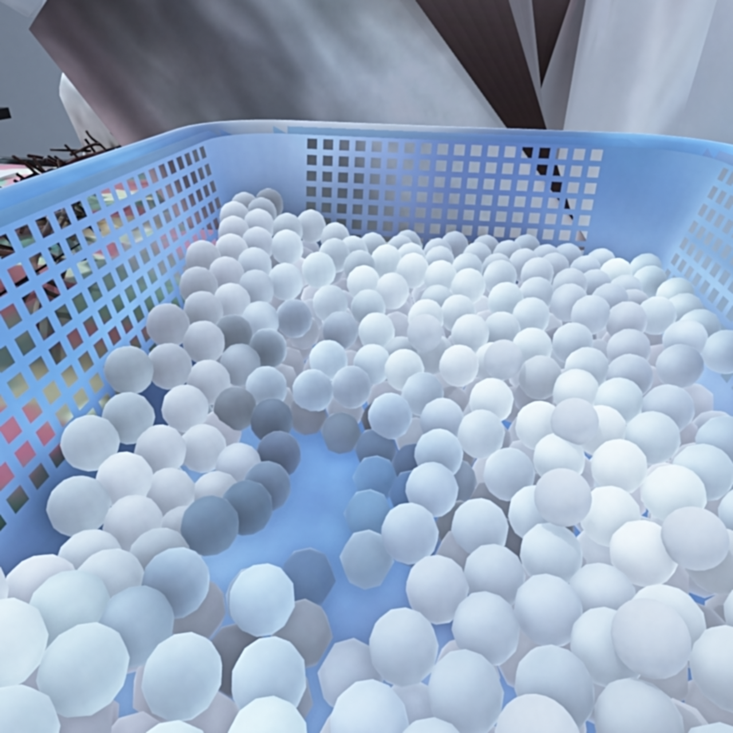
1. Which of these two is further from the camera: the point at <448, 483>, the blue plastic basket located at <660, 199>?
A) the blue plastic basket located at <660, 199> B) the point at <448, 483>
A)
2. How much farther away does the point at <311, 73> sit than the point at <580, 496>?
A) 0.155 meters B) 0.283 meters
A)
3. How far does the camera sit from the point at <698, 358>?
A) 0.134 meters B) 0.257 meters
A)
4. How far back from the lens is the point at <718, 450>?
A) 0.023 meters B) 0.063 meters C) 0.038 meters D) 0.105 meters
D)
5. closest to cam between the point at <445, 355> and the point at <516, 478>?
A) the point at <445, 355> B) the point at <516, 478>
B)
